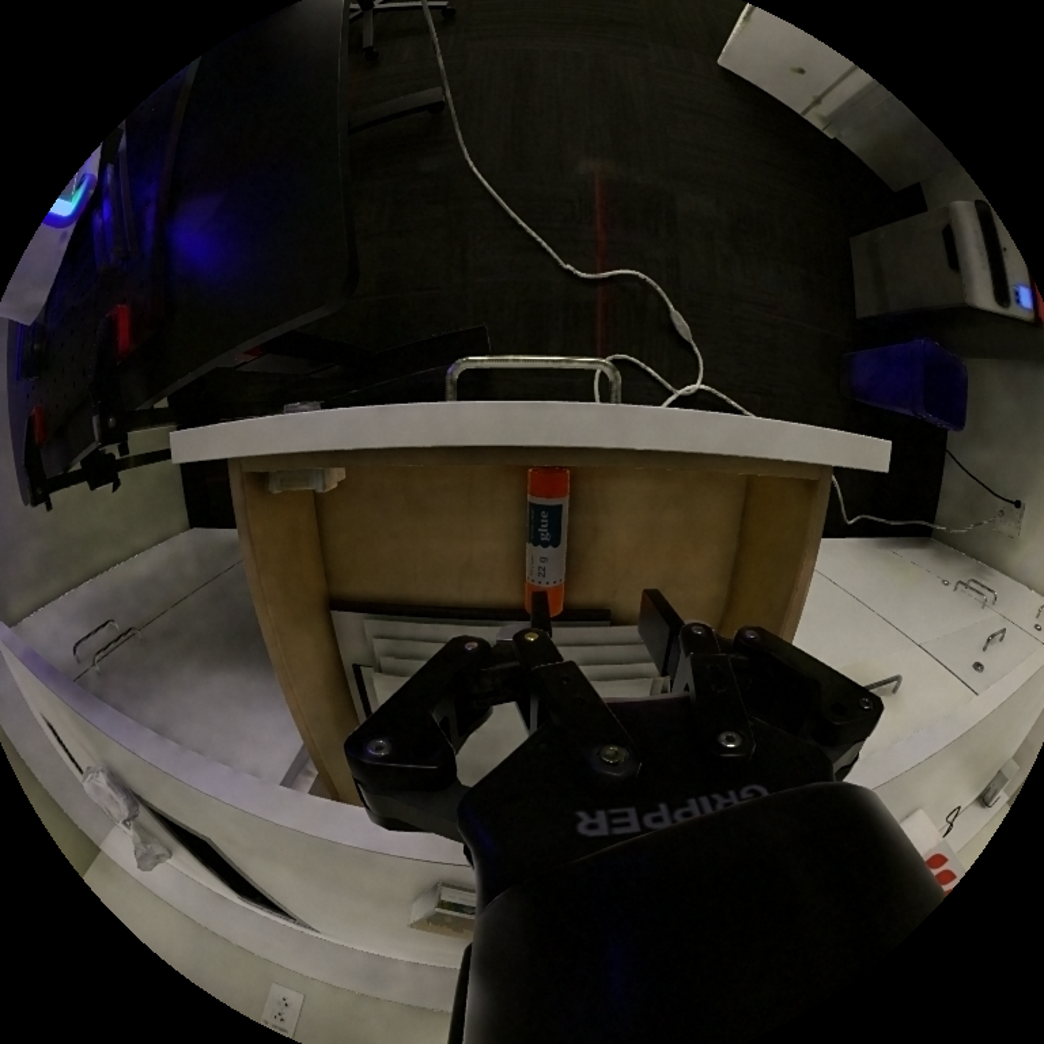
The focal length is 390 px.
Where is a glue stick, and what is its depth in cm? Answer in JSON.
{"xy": [548, 481], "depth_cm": 24.3}
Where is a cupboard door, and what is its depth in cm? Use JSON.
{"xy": [866, 570], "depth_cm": 67.3}
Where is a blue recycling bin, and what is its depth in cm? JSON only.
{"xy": [940, 390], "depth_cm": 58.5}
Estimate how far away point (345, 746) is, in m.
0.07
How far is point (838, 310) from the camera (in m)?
0.80
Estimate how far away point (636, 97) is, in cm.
63.1
